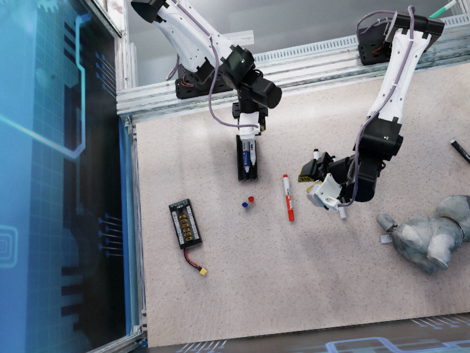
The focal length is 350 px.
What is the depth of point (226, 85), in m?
1.146
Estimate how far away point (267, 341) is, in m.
0.894
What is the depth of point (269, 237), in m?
1.026
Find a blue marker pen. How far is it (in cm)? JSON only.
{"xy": [246, 160], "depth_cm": 105.5}
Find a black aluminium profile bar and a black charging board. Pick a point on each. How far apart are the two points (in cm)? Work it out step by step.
Black aluminium profile bar: at (240, 169), depth ≈ 107.5 cm
Black charging board: at (185, 211), depth ≈ 107.3 cm
Difference in the image plane ≈ 21.4 cm
Depth difference = 107.5 - 107.3 = 0.2 cm
Distance = √(difference in the image plane² + depth difference²) = √(21.4² + 0.2²) = 21.4 cm
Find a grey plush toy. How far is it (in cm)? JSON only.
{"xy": [417, 241], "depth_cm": 84.8}
